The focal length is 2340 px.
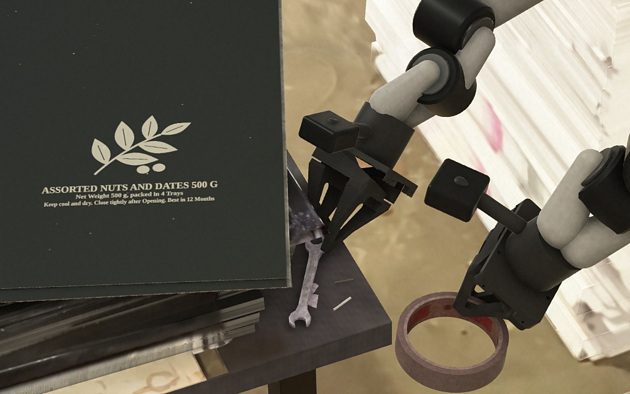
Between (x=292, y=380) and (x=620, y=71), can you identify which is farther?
(x=620, y=71)

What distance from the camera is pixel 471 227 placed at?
11.296 feet

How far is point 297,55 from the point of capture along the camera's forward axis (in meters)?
3.739

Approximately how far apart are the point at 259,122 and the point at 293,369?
0.245 metres

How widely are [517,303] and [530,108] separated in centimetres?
127.0

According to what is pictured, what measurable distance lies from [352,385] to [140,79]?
99.6 cm

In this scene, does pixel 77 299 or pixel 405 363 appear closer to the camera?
pixel 405 363

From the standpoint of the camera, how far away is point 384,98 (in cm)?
225.3

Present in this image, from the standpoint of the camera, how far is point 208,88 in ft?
7.591

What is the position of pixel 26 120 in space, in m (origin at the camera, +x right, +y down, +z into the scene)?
(-0.282, -0.075, 2.285)

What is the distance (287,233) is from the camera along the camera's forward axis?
7.092 ft

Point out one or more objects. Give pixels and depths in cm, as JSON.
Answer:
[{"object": "dark cardboard sheet", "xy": [27, 292], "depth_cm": 211.6}, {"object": "tape roll", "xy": [444, 381], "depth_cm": 195.8}, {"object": "silver wrench", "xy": [309, 280], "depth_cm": 225.1}]

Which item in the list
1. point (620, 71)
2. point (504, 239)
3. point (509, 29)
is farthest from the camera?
point (509, 29)

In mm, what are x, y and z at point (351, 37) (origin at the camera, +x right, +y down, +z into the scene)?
(59, -256, 3768)

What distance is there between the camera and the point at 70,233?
216.8cm

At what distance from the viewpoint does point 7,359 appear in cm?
214.0

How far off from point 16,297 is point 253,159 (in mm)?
275

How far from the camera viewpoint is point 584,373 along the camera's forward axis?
10.587ft
